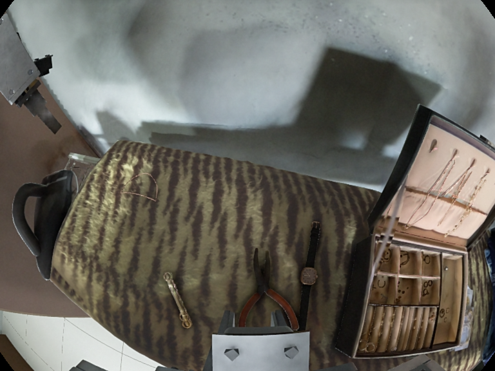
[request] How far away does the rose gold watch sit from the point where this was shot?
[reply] 23.9 centimeters.
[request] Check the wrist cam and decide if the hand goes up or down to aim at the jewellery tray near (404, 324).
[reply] Down.
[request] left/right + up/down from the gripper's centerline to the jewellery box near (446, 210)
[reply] Right 23.2 centimeters and up 7.0 centimeters.
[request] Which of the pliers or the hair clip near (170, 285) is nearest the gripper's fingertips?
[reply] The pliers.
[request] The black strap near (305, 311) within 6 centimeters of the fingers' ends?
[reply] No.
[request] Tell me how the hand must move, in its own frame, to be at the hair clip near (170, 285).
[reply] Left 9.9 centimeters, down 2.1 centimeters and forward 9.3 centimeters.
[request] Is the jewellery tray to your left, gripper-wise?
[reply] No.
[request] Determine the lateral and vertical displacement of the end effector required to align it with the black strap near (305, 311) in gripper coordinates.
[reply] Right 6.7 centimeters and down 5.4 centimeters.
